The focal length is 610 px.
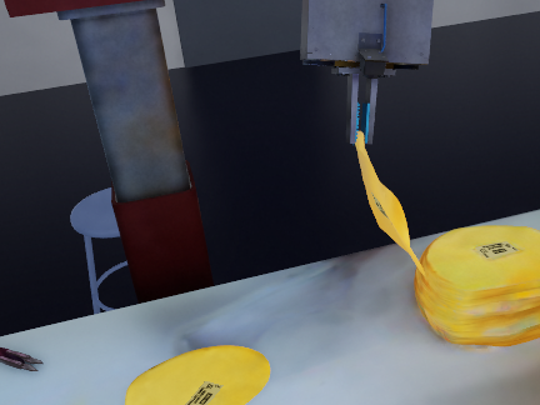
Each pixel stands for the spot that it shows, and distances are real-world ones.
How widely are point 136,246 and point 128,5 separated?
390 mm

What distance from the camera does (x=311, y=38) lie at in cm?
67.7

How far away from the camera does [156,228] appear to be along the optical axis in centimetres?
102.4

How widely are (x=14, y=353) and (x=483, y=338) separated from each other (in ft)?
2.04

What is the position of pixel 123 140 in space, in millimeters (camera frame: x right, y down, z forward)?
(-227, -95, 954)

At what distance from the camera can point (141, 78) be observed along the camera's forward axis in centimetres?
91.8

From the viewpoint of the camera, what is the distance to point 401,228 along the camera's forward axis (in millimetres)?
657

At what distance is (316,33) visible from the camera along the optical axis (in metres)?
0.68

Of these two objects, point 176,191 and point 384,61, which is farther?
point 176,191

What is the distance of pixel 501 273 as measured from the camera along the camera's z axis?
76.9 centimetres

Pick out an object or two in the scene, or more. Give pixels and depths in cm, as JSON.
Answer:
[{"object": "stool", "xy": [99, 213], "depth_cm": 182.1}]

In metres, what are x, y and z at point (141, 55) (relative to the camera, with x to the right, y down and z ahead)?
(-0.187, -0.215, 0.903)

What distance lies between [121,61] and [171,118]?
11.2 centimetres

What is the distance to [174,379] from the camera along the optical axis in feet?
2.52

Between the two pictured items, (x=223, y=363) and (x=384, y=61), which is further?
(x=223, y=363)

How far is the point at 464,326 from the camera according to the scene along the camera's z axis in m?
0.75

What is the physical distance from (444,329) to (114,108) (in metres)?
0.57
